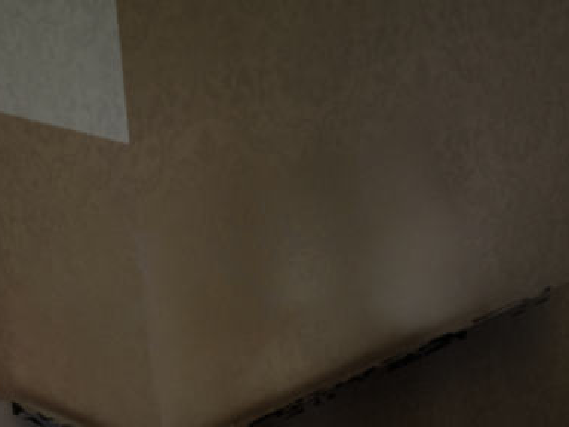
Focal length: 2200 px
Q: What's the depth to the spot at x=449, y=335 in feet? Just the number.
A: 13.8
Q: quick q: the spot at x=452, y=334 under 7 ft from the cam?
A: no
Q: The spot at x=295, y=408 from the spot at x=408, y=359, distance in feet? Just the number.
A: 1.0
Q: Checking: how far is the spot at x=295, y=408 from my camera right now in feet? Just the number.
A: 12.9
